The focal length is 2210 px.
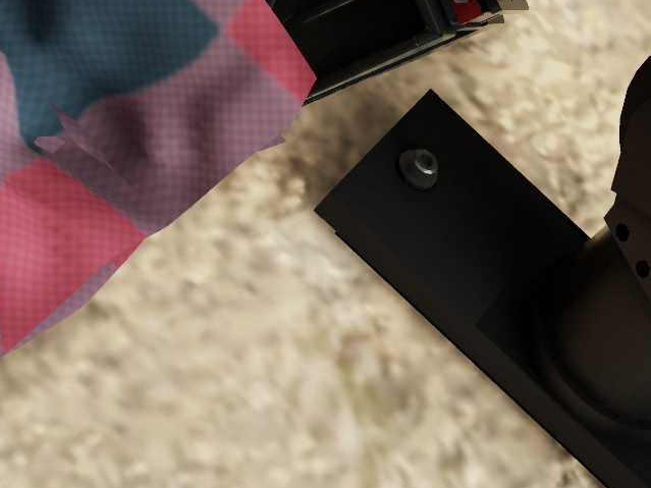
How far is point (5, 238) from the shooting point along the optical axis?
2.118 ft

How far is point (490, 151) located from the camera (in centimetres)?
76.9

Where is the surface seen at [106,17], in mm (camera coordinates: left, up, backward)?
(66, 68, -663)

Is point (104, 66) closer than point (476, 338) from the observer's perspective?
Yes

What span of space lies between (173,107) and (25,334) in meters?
0.09

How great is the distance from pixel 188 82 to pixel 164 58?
0.01 m

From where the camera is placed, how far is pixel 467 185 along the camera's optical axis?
754 millimetres

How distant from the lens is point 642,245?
0.67 m

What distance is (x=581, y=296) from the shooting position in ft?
2.33

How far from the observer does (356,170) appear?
0.73 meters

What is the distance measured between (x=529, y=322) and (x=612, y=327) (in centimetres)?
3.6

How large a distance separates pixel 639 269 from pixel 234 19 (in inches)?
5.71

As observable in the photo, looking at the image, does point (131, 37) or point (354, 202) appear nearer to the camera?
point (131, 37)

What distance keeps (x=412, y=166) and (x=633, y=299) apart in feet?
0.31

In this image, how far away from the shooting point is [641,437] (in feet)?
2.38

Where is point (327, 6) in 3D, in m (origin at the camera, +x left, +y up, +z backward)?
(-0.001, 0.074, -0.690)

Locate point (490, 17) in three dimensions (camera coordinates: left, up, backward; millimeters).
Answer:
(-53, 72, -705)

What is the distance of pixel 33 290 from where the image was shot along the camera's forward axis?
64.7cm

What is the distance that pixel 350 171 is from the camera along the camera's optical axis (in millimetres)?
730

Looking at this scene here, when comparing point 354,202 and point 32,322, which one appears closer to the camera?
point 32,322

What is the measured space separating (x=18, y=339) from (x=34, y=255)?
2.9cm
